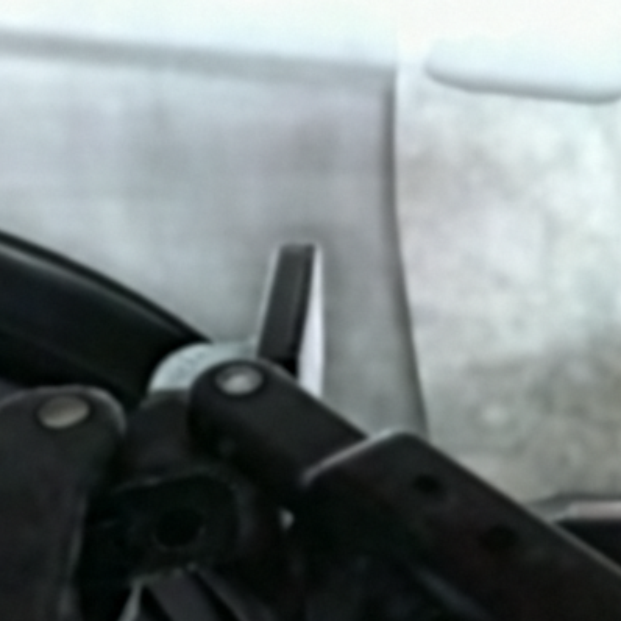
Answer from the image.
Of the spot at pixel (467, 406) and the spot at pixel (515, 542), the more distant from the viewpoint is the spot at pixel (467, 406).
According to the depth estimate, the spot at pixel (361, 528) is 3.5 inches from the camera.
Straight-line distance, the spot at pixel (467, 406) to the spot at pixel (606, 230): 1.7 inches.
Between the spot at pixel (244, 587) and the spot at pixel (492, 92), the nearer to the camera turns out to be the spot at pixel (244, 587).
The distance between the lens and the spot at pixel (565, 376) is 7.2 inches.
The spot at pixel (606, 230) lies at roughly 6.6 inches from the camera.
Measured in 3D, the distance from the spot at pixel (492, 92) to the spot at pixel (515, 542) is 3.8 inches.
